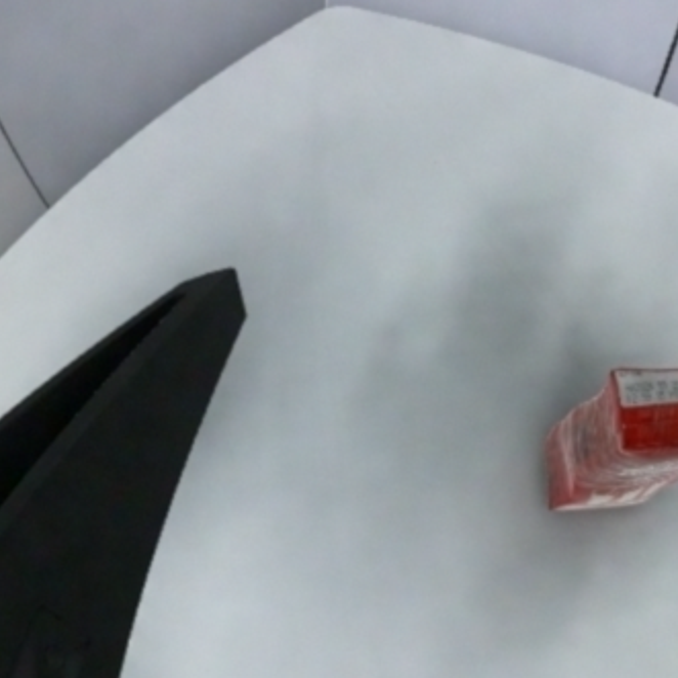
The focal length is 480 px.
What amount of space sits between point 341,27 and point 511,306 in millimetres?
359

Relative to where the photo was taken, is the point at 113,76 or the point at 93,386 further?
the point at 113,76

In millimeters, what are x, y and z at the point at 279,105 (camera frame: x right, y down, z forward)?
(-55, -184, 360)

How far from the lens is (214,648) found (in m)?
0.19

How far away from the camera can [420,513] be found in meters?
0.21

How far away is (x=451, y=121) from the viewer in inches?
12.94

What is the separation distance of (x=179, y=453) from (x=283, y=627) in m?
0.17

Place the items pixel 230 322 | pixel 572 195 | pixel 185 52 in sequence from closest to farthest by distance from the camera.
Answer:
pixel 230 322 → pixel 572 195 → pixel 185 52

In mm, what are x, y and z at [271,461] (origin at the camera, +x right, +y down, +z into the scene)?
(-33, 58, 226)

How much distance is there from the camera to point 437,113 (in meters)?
0.34

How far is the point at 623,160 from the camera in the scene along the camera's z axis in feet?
0.96

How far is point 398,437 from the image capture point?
22.4 cm

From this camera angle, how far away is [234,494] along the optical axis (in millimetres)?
220

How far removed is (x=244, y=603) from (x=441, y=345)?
159 millimetres

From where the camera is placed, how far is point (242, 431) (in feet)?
0.77

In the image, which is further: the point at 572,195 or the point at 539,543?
the point at 572,195

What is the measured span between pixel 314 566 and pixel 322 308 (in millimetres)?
132

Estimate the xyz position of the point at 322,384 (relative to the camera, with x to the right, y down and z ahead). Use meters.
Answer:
(-0.008, 0.022, 0.242)

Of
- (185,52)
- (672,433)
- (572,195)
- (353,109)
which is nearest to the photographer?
(672,433)

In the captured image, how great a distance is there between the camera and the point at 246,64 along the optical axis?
15.79 inches

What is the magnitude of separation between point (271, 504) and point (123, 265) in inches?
6.97

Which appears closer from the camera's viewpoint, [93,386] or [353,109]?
[93,386]

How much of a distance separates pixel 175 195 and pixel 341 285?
0.14 metres
